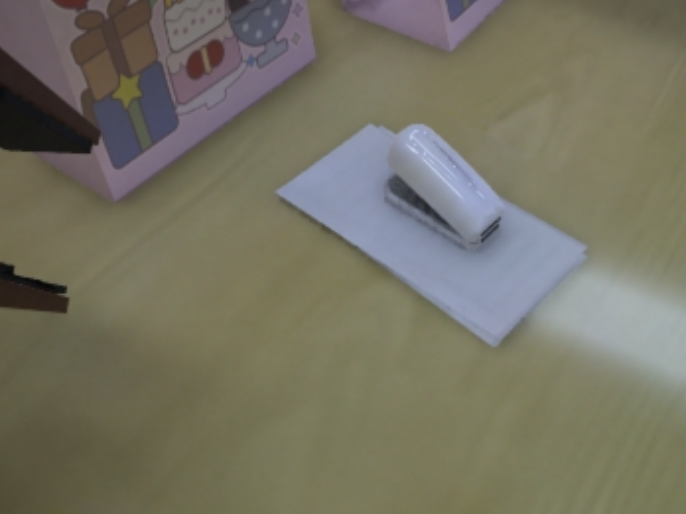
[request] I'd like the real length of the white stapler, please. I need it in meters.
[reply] 0.061
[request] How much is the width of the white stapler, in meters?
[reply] 0.036
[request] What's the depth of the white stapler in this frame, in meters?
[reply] 0.334
